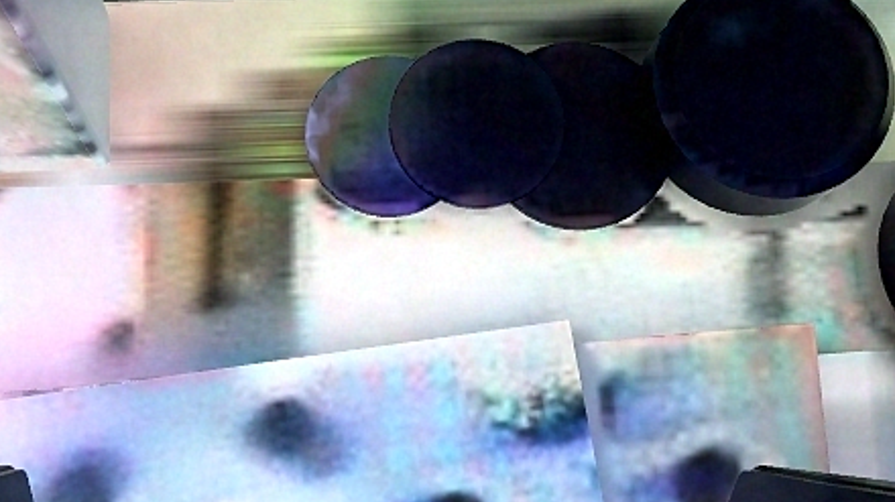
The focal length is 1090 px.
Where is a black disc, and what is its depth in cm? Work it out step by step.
Position in the image: (599, 192)
Endpoints: (585, 231), (605, 46)
Size in pixels = sqrt((605 - 585)^2 + (231 - 46)^2) = 186 px
Physical size ≈ 4.9 cm
Depth = focal length * physical size / size in pixels = 1090 * 4.9 / 186 = 28.7 cm
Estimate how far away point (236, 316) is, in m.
0.269
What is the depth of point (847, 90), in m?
0.259
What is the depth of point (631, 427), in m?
0.261
